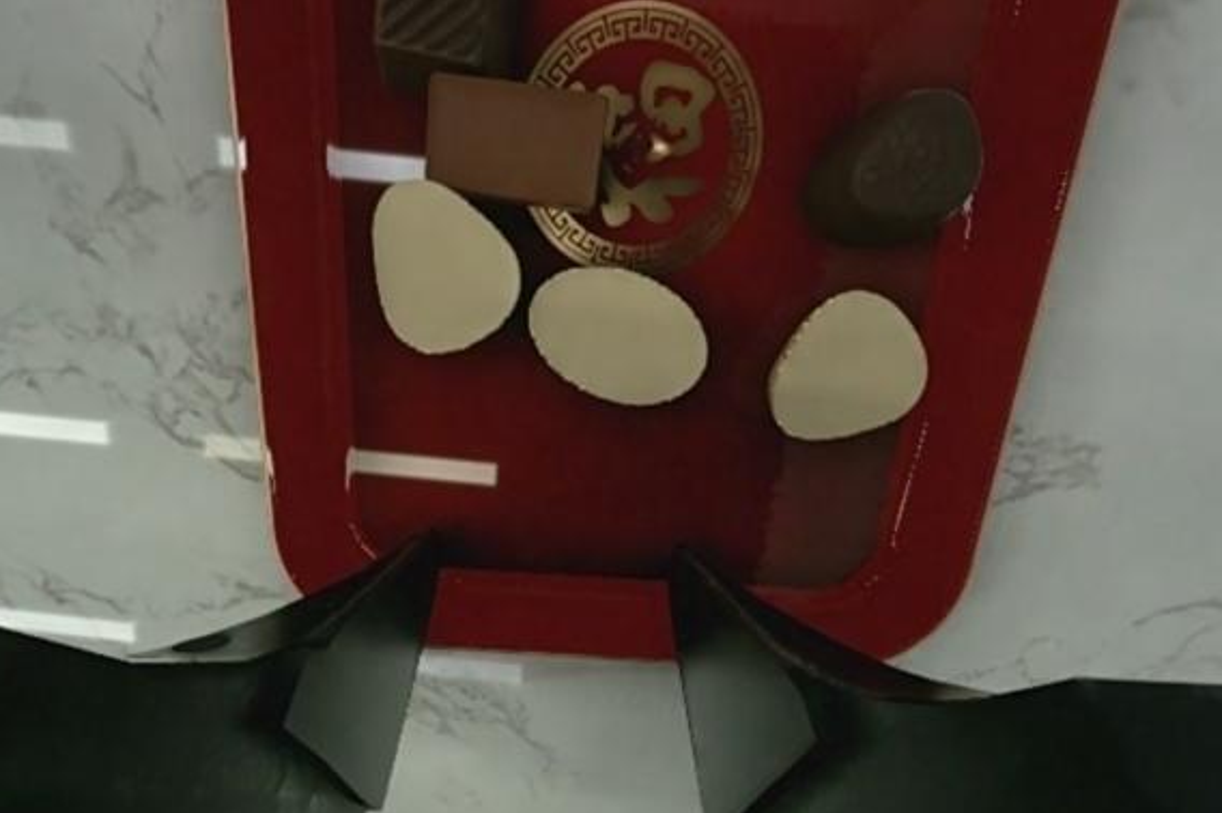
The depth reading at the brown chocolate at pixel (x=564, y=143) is 116 mm.
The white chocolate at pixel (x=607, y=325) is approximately 28 mm in width.
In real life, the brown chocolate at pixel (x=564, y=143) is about 36 mm long.
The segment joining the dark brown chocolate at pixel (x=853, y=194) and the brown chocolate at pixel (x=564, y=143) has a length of 60 mm.
